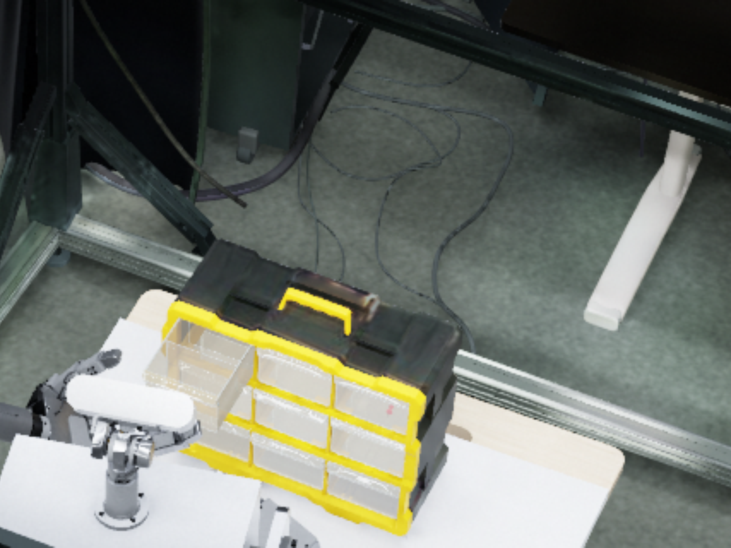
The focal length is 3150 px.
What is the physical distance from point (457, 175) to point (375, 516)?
5.592 feet

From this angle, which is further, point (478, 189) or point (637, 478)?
point (478, 189)

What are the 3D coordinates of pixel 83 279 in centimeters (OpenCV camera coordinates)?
(-53.0, 1.1, 591.4)

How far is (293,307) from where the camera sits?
14.578 feet

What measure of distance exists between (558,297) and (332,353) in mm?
1630

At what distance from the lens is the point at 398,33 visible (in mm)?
5234

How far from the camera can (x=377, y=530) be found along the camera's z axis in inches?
180.21

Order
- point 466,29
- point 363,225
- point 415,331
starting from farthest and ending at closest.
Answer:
1. point 363,225
2. point 466,29
3. point 415,331

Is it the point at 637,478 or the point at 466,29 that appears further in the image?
the point at 637,478

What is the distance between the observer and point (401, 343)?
14.473 ft

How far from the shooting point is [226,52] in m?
5.981

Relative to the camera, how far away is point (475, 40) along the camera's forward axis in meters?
5.184

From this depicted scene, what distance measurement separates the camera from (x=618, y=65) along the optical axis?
5315 mm

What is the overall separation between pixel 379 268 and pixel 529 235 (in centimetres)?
30.9

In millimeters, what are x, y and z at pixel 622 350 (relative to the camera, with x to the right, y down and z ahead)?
(479, 142, 5881)

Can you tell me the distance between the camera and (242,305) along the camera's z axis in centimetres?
445.1

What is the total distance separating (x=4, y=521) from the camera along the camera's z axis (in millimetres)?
3828

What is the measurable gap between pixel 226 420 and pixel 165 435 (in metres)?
0.207

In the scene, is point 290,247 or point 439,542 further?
point 290,247

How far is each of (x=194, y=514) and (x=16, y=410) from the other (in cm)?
46.9

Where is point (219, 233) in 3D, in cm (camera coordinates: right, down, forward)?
(-27.8, -7.7, 602.0)

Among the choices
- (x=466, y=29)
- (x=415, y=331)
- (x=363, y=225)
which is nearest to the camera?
(x=415, y=331)

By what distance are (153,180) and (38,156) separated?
0.223 metres
